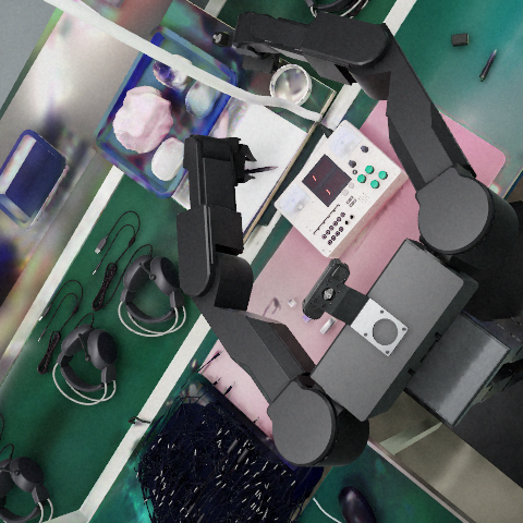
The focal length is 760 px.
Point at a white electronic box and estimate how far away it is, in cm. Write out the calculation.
Position in the image: (351, 195)
Edge pixels: (297, 229), (373, 142)
Size in pixels = √((373 − 297)² + (229 − 142)²) = 116 px
Physical size ≈ 24.6 cm
Depth = focal length × physical size ÷ size in pixels = 760 × 24.6 ÷ 116 = 161.2 cm
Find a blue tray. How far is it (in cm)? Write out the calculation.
Position in the image: (25, 174)
Edge pixels: (6, 215), (50, 143)
Size in pixels = √((50 − 6)² + (215 − 143)²) = 84 px
Physical size ≈ 22.1 cm
Depth = focal length × physical size ÷ size in pixels = 760 × 22.1 ÷ 84 = 200.0 cm
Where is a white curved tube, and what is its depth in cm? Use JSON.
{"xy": [92, 17], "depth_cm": 104.7}
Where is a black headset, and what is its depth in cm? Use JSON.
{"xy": [29, 477], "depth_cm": 187.1}
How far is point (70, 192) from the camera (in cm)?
195.4
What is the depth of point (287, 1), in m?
1.772
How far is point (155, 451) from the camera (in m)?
1.780
